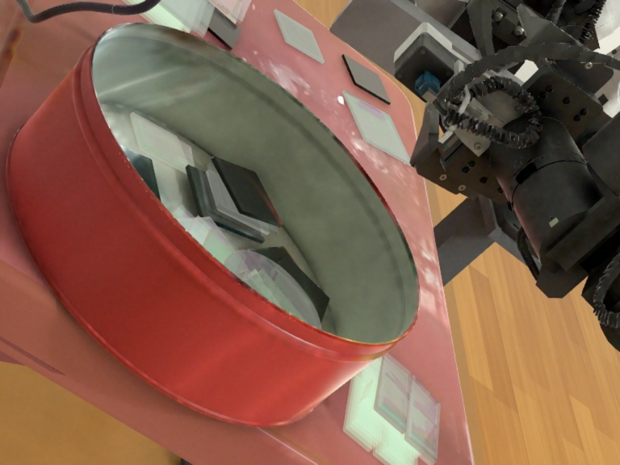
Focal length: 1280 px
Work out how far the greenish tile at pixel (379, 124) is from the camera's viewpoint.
126.6 cm.
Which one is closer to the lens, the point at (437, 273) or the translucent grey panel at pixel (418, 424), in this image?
The translucent grey panel at pixel (418, 424).
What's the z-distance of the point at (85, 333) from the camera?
73.2 cm.
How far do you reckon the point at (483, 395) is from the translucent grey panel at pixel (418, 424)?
158.2 cm.
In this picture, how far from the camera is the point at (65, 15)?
96.0 cm.
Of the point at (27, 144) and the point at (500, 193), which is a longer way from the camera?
The point at (500, 193).
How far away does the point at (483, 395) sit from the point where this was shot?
240.5 cm.
